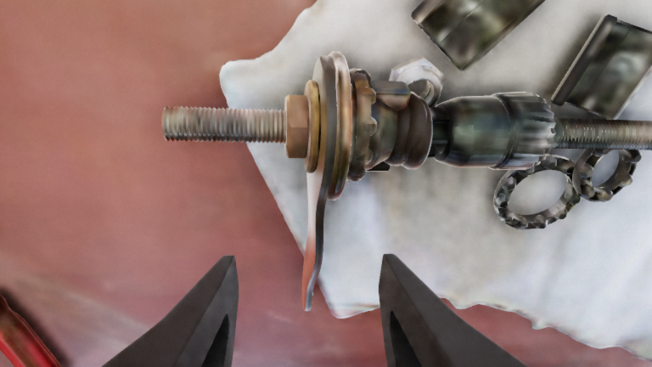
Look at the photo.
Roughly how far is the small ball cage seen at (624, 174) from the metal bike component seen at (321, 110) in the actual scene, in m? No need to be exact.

I get 0.12 m.

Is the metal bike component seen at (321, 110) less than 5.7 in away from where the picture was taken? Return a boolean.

true

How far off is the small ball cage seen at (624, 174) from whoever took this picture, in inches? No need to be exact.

About 6 in.

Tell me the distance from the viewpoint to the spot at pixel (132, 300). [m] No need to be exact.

Close to 0.18 m.

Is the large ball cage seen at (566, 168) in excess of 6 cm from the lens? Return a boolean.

true

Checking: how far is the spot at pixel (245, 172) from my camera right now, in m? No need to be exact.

0.15 m.

